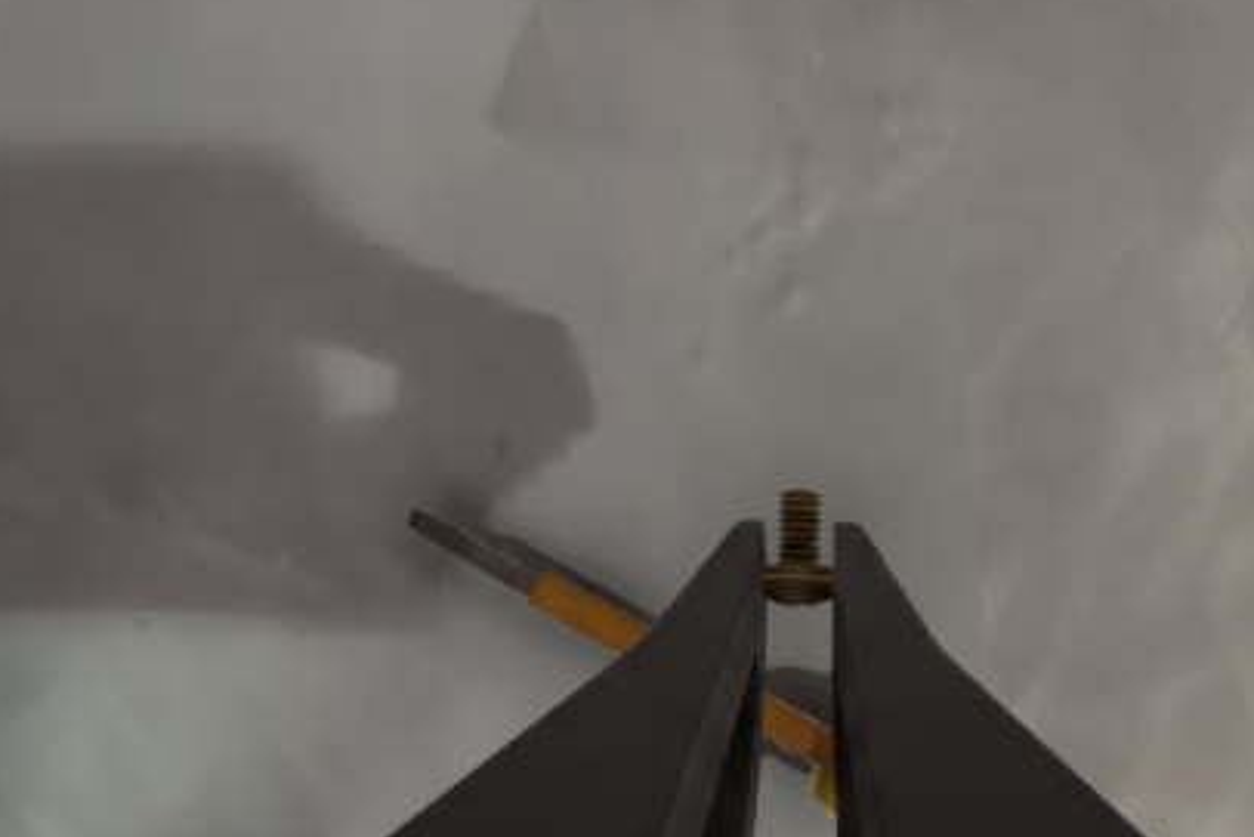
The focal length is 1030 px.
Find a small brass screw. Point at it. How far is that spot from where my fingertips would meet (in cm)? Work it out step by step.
Where the fingertips would meet: at (799, 563), depth: about 12.1 cm
Small brass screw: at (807, 588), depth: about 11.3 cm
Ahead = object depth - fingertip depth = 11.3 - 12.1 = -0.8 cm
Right of the fingertips: about 0.1 cm
Down from the fingertips: about 0.2 cm
Distance = sqrt(ahead^2 + right^2 + down^2) = sqrt((-0.8)^2 + 0.1^2 + 0.2^2) = 0.8 cm
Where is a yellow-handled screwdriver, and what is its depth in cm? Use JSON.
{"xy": [557, 606], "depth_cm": 15.6}
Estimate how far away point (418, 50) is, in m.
0.155
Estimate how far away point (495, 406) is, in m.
0.163
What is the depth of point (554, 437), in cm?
16.4
